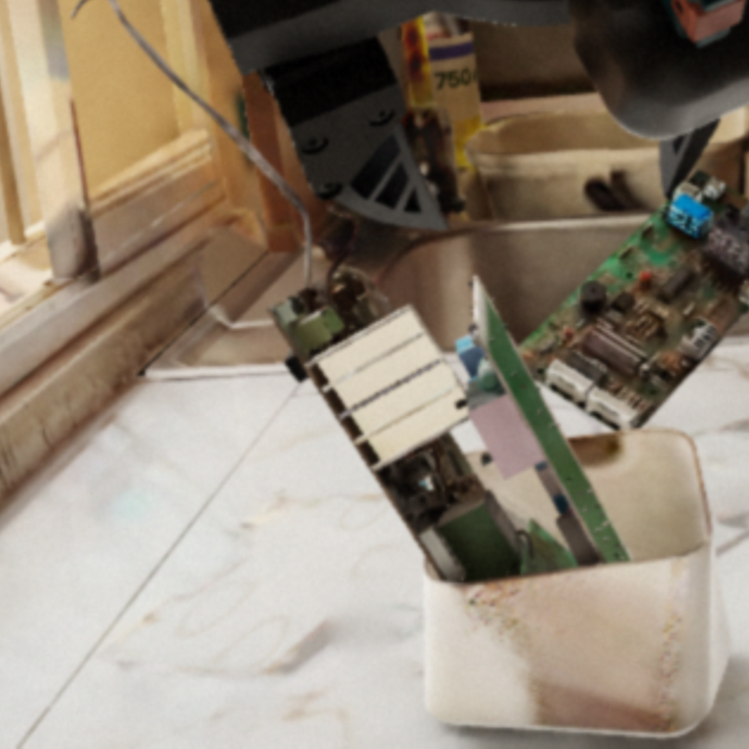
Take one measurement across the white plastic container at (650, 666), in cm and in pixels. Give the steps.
Real size ≈ 10.4 cm
Edges: (423, 582), (720, 582)
Size in the image = 720 - 423 = 297 px
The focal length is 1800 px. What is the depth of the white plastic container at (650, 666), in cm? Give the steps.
Depth = focal length * real size / size in the image = 1800 * 10.4 / 297 = 63.0 cm
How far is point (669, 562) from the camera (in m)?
0.598
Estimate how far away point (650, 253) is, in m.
0.812
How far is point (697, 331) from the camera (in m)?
0.775
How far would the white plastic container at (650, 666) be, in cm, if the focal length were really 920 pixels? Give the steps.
Depth = focal length * real size / size in the image = 920 * 10.4 / 297 = 32.2 cm
